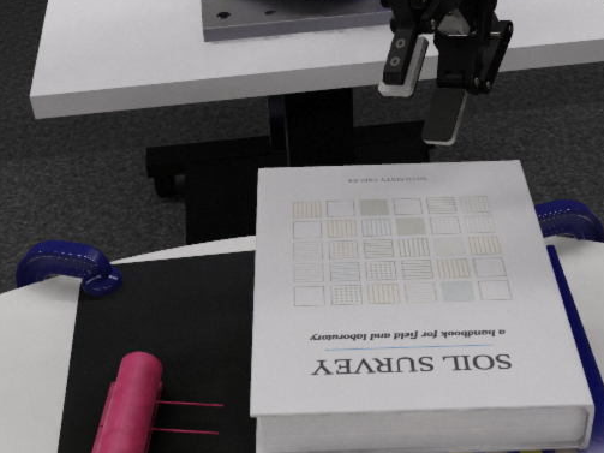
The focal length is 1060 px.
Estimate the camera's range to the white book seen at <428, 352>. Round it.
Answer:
Measured from the camera, the white book seen at <428, 352> is 58 cm away.
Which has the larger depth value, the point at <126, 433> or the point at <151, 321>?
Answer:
Between the point at <126, 433> and the point at <151, 321>, the more distant from the lens is the point at <151, 321>.
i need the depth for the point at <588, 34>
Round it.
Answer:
Relative to the camera, the point at <588, 34> sits at a depth of 108 cm.
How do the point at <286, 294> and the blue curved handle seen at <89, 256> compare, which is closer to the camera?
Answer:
In the depth comparison of the point at <286, 294> and the blue curved handle seen at <89, 256>, the closer one is the point at <286, 294>.
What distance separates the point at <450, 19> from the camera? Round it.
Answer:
From the lens, the point at <450, 19> is about 69 cm away.
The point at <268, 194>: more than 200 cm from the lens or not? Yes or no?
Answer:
No
